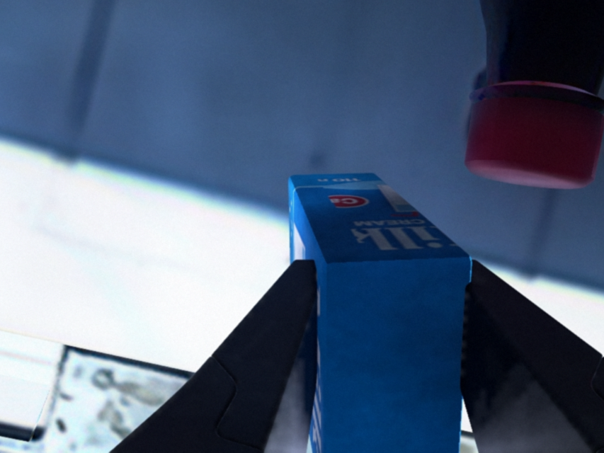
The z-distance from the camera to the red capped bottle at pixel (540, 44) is 13.9 cm.
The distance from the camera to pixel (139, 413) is 23.3 cm.
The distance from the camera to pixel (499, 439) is 8.8 cm.
